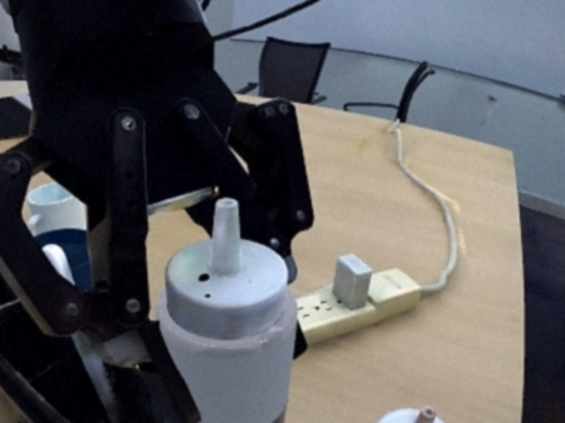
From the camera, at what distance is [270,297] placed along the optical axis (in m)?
0.122

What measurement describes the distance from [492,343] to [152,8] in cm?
47.9

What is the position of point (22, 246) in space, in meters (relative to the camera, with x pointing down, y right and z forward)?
(0.008, -0.071, 0.103)

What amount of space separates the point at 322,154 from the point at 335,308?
631mm

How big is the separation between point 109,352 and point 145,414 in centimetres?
17.5

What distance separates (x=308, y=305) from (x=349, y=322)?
4.8cm

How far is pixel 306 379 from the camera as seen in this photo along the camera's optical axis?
0.386 metres

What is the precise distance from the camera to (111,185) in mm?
122

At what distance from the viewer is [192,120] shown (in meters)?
0.146

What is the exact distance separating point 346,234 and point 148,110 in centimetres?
54.3

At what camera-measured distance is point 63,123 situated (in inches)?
4.81

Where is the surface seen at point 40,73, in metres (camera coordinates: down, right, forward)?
(-0.047, -0.078, 0.120)

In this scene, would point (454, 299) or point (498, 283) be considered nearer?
point (454, 299)

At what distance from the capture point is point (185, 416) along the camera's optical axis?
124 millimetres

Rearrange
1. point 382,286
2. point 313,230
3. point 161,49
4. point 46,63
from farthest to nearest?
1. point 313,230
2. point 382,286
3. point 161,49
4. point 46,63

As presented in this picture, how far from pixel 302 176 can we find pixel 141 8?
0.305 feet

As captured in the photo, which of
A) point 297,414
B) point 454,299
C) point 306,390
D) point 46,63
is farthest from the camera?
point 454,299

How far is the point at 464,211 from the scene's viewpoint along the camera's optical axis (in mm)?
786

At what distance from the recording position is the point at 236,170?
15.2 centimetres

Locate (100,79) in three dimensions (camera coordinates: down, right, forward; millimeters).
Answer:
(-45, -61, 132)

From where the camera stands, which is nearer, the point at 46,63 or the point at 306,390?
the point at 46,63

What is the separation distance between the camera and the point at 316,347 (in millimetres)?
428
